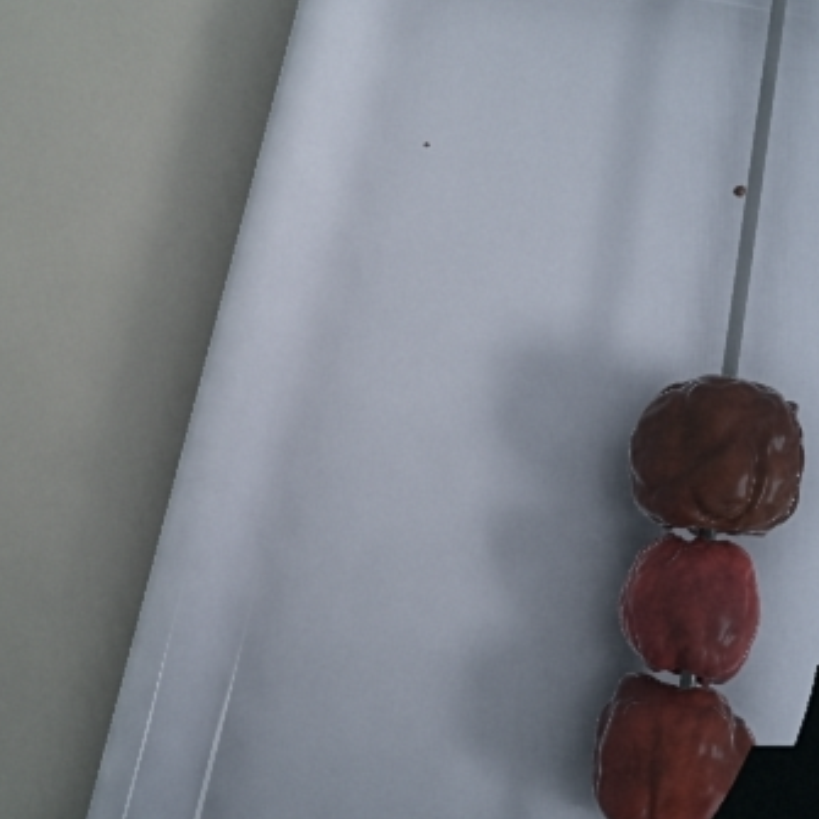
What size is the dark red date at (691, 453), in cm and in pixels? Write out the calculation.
Real size ≈ 2.7 cm
Opposite edges: (628, 451), (804, 458)
Apparent size = √((804 − 628)² + (458 − 451)²) = 176 px
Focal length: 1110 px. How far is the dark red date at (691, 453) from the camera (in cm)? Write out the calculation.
Depth = focal length × real size / apparent size = 1110 × 2.7 / 176 = 17.0 cm
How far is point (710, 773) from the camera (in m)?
0.167
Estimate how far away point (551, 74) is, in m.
0.215
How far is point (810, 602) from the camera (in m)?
0.195
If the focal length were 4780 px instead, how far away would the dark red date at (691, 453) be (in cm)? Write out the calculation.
Depth = focal length × real size / apparent size = 4780 × 2.7 / 176 = 73.3 cm
